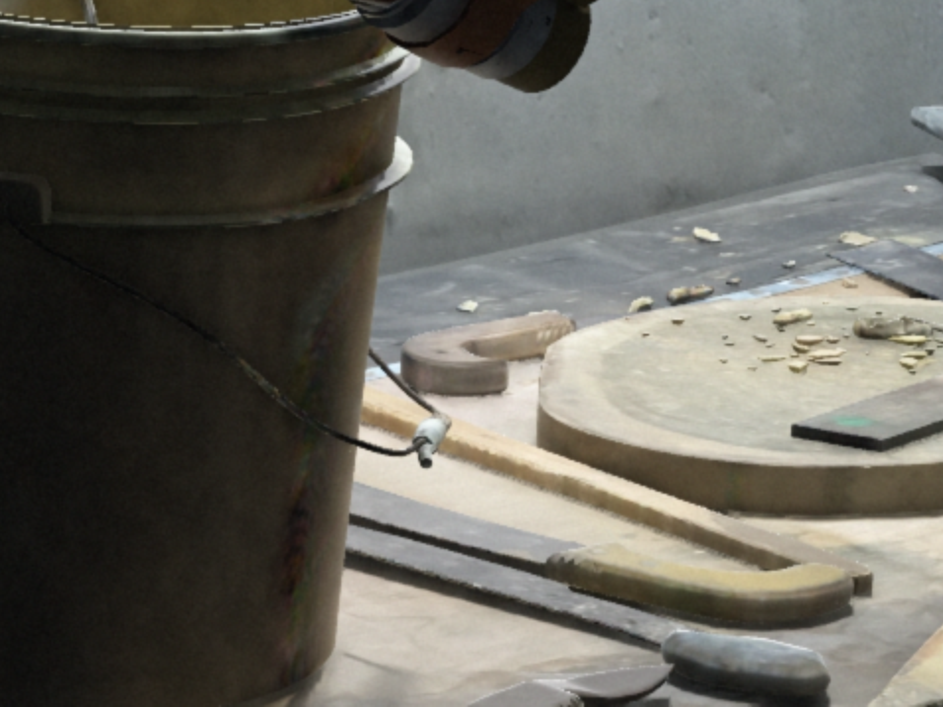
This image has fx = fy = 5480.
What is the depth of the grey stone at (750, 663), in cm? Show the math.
Real size ≈ 9.2 cm
Opposite edges: (661, 653), (828, 673)
Apparent size = √((828 − 661)² + (673 − 653)²) = 168 px
Depth = focal length × real size ÷ apparent size = 5480 × 9.2 ÷ 168 = 300.1 cm
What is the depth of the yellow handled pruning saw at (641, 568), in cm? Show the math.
Real size ≈ 28.4 cm
Opposite edges: (377, 522), (845, 605)
Apparent size = √((845 − 377)² + (605 − 522)²) = 475 px
Depth = focal length × real size ÷ apparent size = 5480 × 28.4 ÷ 475 = 327.6 cm
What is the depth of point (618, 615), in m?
3.02
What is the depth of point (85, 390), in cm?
277.5
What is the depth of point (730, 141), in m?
3.97
